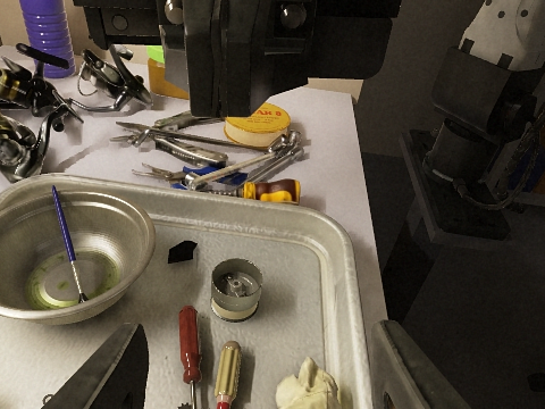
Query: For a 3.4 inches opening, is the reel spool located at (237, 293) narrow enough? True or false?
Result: True
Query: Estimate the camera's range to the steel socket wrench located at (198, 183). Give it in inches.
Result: 17 inches from the camera.
